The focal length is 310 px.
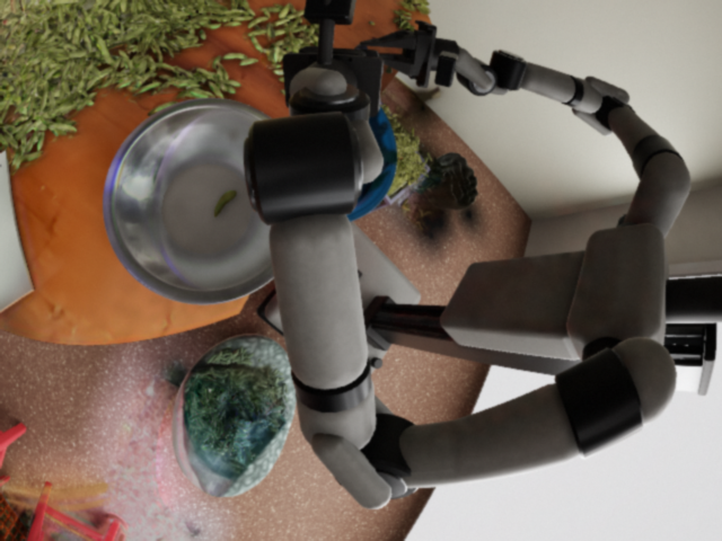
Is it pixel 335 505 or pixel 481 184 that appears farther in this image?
pixel 481 184

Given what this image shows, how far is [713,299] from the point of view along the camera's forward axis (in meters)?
0.20

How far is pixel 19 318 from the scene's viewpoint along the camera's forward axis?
228mm

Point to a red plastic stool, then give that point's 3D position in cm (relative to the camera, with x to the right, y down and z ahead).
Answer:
(114,522), at (-101.9, 104.2, 69.2)

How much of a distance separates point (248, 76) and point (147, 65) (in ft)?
0.54

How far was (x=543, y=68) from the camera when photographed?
40.5cm

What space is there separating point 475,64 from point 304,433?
1.735ft

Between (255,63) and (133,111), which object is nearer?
(133,111)

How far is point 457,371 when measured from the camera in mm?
1602

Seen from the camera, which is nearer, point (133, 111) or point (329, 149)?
point (329, 149)

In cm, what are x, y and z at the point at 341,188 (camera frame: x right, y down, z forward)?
(-1.0, -4.3, 16.0)

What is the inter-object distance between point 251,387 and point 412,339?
1.725 ft

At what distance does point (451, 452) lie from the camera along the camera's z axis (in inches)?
9.25

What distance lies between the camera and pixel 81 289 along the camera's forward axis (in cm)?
28.3

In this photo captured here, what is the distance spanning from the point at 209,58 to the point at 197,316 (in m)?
0.39

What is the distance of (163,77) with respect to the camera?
1.076ft

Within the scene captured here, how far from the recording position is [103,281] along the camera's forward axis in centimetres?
29.9

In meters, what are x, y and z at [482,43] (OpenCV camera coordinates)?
(0.568, -1.064, 1.116)

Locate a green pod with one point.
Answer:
(226,17)
